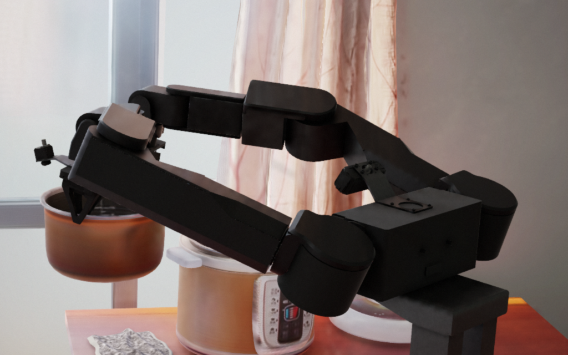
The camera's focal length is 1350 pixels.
Depth to the surface at (248,204), please.
Answer: ~2.03 metres
Which has the larger distance to the camera, the surface at (335,283) or the surface at (101,249)?
Answer: the surface at (101,249)
From the camera, how far is the surface at (257,306)?
Answer: ~2.54 metres
Depth estimate for the surface at (134,304), please.
Answer: ~3.04 metres
is the camera less than 1 metre away from the surface at (162,198)
(yes/no)
Answer: no
From this vantage point, how far off is the surface at (434,225)?
Answer: ~2.14 metres
